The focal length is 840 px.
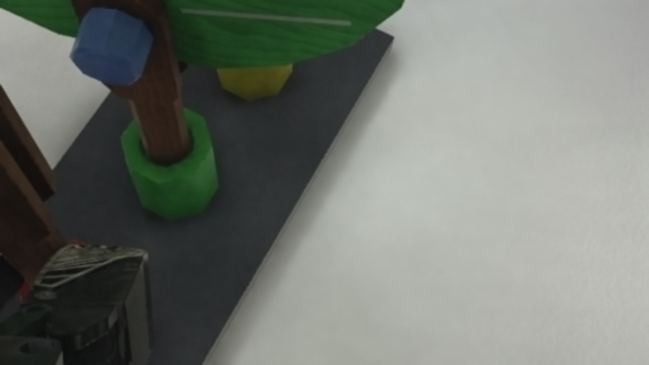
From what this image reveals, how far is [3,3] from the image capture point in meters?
0.242

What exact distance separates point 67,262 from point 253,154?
14.3 centimetres

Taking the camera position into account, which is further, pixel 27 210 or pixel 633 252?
pixel 633 252

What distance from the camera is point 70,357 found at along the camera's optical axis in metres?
0.172

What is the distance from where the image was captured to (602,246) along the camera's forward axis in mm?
358

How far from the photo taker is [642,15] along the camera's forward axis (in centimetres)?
40.8

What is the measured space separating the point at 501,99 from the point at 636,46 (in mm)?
75

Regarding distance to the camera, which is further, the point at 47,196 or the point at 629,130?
the point at 629,130

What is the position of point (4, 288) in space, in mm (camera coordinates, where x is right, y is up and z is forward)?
(-96, -32, 251)

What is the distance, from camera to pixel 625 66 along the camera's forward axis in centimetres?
39.6

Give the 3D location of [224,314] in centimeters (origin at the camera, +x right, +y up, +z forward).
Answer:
(-3.9, -5.2, 32.7)

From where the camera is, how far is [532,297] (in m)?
0.348

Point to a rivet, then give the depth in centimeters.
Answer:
(115, 56), 21.6 centimeters

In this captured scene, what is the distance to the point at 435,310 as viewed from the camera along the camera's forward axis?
343 mm

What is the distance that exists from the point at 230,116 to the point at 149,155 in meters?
0.060

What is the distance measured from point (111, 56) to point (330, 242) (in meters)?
0.159

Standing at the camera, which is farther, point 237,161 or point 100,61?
point 237,161

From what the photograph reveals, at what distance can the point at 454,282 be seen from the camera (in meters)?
0.349
